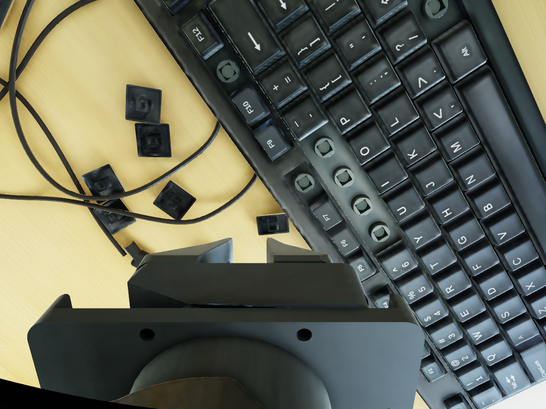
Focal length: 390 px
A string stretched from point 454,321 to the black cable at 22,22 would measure 28 cm.
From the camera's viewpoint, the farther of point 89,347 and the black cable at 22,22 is the black cable at 22,22.
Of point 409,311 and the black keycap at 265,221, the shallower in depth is point 409,311.
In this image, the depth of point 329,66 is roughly 18 cm.
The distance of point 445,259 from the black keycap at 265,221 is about 10 cm.
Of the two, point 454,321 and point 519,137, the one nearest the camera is point 519,137.
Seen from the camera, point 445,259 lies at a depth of 21 cm.
